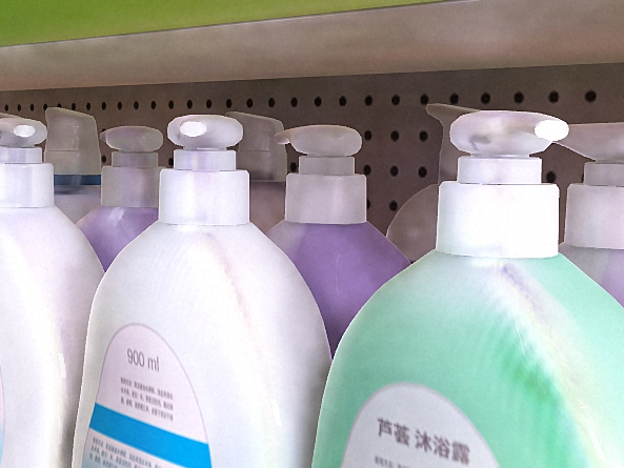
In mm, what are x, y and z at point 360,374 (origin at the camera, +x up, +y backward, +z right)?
(-44, -334, 15)

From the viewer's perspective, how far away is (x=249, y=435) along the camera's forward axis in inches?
14.87

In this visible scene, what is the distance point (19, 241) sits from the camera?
19.29 inches

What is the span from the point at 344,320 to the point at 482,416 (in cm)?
14.2

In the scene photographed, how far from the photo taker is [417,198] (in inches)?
25.29

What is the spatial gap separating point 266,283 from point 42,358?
0.436 feet

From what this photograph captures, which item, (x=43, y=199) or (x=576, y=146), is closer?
(x=576, y=146)

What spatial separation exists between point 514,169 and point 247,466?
5.64 inches

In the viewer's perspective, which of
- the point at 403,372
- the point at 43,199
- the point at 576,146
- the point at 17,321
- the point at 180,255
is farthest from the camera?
the point at 43,199

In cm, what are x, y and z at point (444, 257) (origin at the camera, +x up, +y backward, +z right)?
(-0.7, -32.1, 3.9)

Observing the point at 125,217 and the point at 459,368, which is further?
the point at 125,217

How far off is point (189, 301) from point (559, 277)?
0.462 ft

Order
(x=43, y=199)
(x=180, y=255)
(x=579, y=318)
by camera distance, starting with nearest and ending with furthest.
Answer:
(x=579, y=318)
(x=180, y=255)
(x=43, y=199)

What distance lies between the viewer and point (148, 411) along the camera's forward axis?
411mm

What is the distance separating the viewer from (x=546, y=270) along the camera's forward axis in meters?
0.311

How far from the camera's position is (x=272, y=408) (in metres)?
0.378

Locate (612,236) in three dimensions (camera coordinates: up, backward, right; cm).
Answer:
(-0.1, -36.2, 10.0)

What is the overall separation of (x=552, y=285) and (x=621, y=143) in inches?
3.15

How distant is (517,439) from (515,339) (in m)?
0.027

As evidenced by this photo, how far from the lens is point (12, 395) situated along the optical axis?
480 millimetres

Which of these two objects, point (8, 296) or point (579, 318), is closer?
point (579, 318)

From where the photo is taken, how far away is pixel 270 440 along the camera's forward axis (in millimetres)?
377

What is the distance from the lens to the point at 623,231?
0.361m
